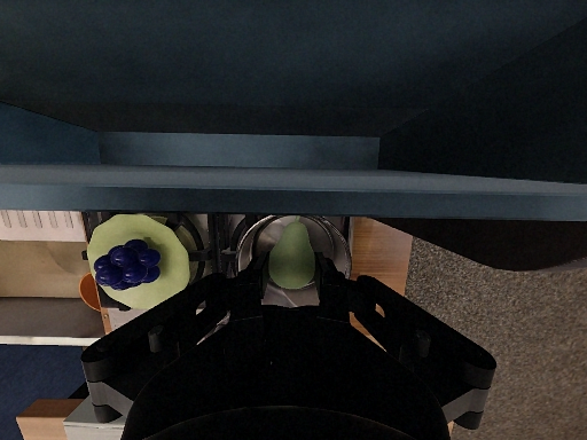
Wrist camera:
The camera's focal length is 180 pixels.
Operator: Quick one: depth of the green pear seen at column 283, row 270 (centimetres)? Reply in plain English.
Robot: Looks like 13.3 cm.
Operator: Estimate how far from the lens the blue fruit seen at column 108, row 267 is. (Unit: centimetres) Reply in plain English.
Robot: It's about 14.1 cm away.
Operator: How far does the camera sit from the spot at column 577, row 229 (centimetres)? Reply in plain English.
Robot: It's roughly 5.2 cm from the lens.
Operator: the spot at column 180, row 139 vs the spot at column 422, row 96, which is further away
Reply in plain English.
Robot: That would be the spot at column 180, row 139.
